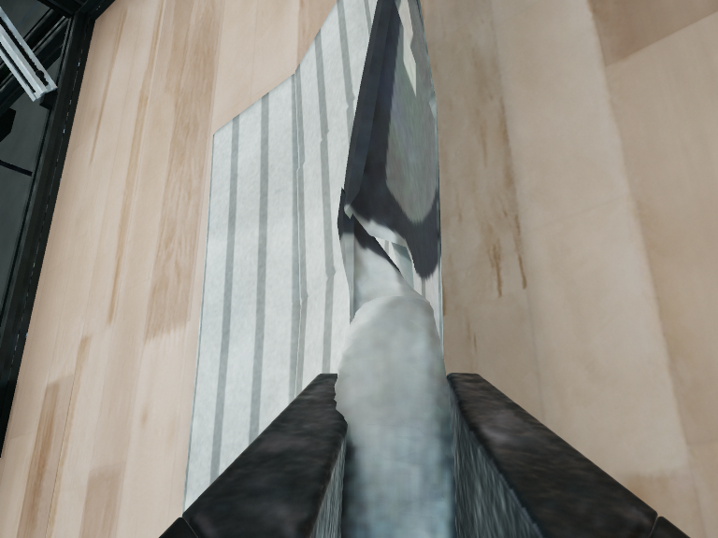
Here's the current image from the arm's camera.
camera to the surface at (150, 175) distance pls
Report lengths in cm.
51.0 cm
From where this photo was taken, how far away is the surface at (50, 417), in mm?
489 mm
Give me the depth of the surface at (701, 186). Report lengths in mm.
223 mm
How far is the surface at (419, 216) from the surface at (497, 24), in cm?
18.8 cm
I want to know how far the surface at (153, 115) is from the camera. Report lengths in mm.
542 mm
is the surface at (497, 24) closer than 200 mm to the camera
nope
